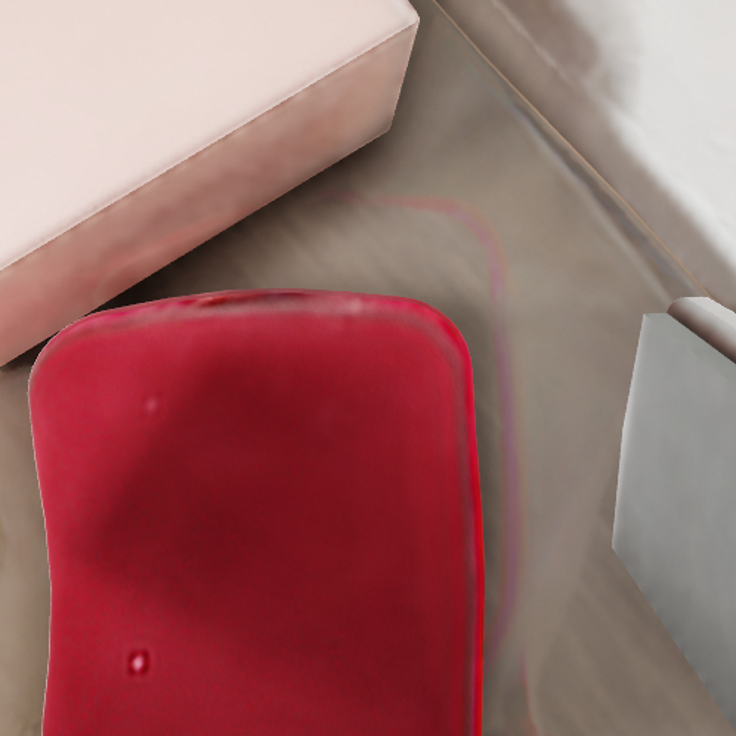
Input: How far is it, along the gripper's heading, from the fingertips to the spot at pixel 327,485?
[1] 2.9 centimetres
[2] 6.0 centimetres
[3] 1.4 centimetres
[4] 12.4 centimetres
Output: 3
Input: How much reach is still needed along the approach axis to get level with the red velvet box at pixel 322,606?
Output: 0.7 centimetres.
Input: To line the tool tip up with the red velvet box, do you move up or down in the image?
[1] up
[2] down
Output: 2
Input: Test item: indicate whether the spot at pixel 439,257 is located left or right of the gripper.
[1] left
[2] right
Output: 2
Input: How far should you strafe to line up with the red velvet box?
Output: Right 0.5 centimetres.
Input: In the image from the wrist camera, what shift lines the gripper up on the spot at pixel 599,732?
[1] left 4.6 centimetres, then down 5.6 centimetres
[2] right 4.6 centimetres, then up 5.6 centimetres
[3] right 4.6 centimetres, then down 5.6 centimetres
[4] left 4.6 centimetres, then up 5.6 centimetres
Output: 3
